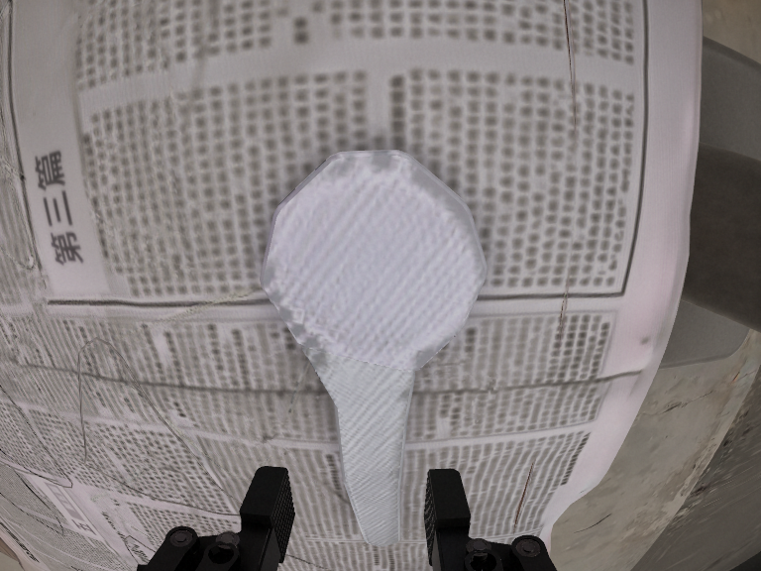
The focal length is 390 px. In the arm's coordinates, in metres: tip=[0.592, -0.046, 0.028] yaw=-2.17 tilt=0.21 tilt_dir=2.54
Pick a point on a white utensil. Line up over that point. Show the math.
White utensil: at (367, 271)
Spot straight below the gripper: (360, 445)
Gap right in the picture ~ 0.003 m
Gap up in the picture ~ 0.054 m
Picture right, in the arm's axes = (cos(yaw), sin(yaw)) = (cos(-2.17), sin(-2.17)) = (-0.564, -0.826)
Picture up, in the arm's axes = (-sin(yaw), cos(yaw)) = (0.826, -0.564)
Move = gap right * picture right + gap up * picture up = 0.003 * (-0.564, -0.826) + 0.054 * (0.826, -0.564) = (0.043, -0.033) m
New position = tip + move = (0.592, -0.046) + (0.043, -0.033) = (0.635, -0.079) m
Length of the move = sqrt(0.043**2 + (-0.033)**2) = 0.054 m
Already lined up (within 0.02 m)? 0.054 >= 0.02, so no
